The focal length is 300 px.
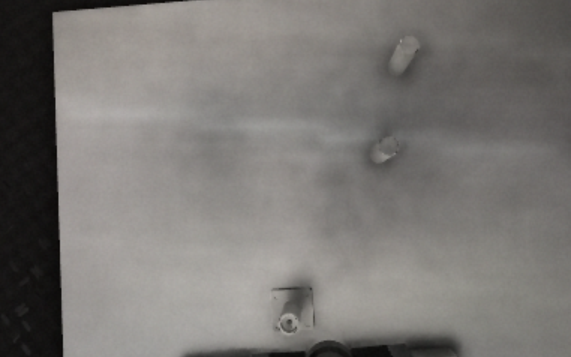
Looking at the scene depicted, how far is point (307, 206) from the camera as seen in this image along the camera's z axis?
0.13 metres

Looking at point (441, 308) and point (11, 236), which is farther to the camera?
point (11, 236)

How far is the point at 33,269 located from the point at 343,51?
17.3 cm

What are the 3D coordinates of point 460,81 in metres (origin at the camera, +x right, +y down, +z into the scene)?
(0.077, -0.042, 0.128)

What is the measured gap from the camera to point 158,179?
0.14m

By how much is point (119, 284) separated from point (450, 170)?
15.2 cm

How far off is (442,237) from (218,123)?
11.0 cm

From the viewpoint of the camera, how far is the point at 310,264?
0.421 feet

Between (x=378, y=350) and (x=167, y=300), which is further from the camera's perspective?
(x=167, y=300)

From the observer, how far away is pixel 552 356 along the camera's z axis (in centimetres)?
11.4

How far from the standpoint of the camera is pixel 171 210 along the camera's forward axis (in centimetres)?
13.7

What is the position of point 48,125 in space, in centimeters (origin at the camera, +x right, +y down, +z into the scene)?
(-11.0, -2.4, 15.4)

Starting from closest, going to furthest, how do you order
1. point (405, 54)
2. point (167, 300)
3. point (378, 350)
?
point (378, 350) < point (405, 54) < point (167, 300)

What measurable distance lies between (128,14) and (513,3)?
173mm

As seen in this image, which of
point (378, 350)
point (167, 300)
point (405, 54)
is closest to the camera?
point (378, 350)

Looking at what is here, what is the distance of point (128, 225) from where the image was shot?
139 millimetres

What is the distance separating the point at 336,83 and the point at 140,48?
90mm

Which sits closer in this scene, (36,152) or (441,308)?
(441,308)

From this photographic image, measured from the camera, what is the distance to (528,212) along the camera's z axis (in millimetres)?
120

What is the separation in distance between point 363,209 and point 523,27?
0.350ft

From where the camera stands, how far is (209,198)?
0.14 m

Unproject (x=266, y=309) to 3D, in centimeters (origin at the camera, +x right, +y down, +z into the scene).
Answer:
(-0.8, 5.7, 12.9)

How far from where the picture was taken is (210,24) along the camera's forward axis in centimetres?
14.3
